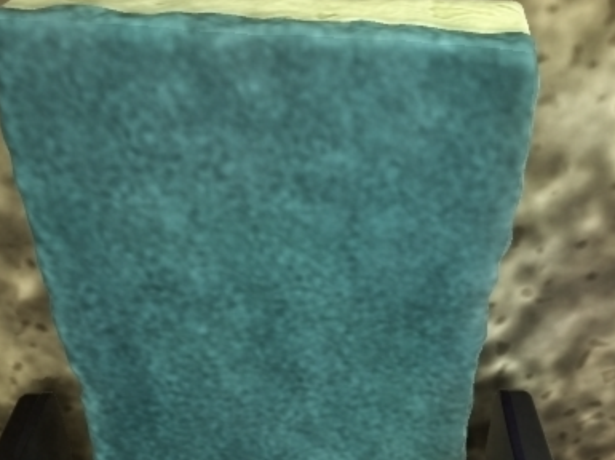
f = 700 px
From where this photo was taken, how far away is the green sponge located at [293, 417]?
4.9in.
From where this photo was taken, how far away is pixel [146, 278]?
4.2in.
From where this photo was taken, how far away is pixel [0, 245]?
5.0in.
